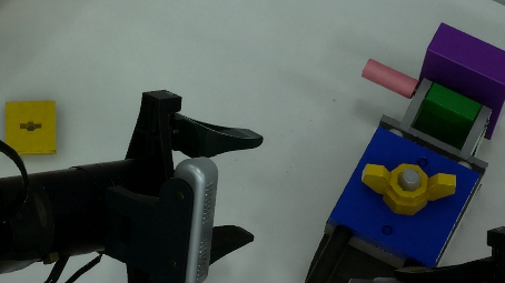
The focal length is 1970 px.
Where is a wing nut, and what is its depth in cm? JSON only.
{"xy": [375, 177], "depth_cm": 150.6}
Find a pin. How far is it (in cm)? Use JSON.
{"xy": [372, 73], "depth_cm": 158.1}
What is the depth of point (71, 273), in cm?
160.5
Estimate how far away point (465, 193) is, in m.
1.537
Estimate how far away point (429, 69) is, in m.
1.579
